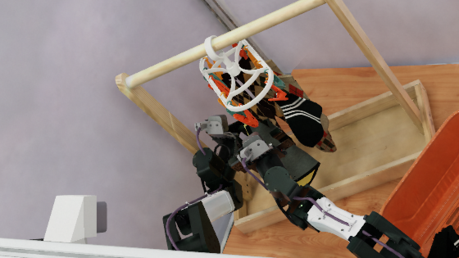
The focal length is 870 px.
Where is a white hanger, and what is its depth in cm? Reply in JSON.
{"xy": [232, 110], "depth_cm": 186.0}
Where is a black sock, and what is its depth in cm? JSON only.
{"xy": [438, 251], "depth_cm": 199.2}
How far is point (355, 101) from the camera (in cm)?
239.1
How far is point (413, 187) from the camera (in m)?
1.985
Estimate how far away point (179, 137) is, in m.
2.114
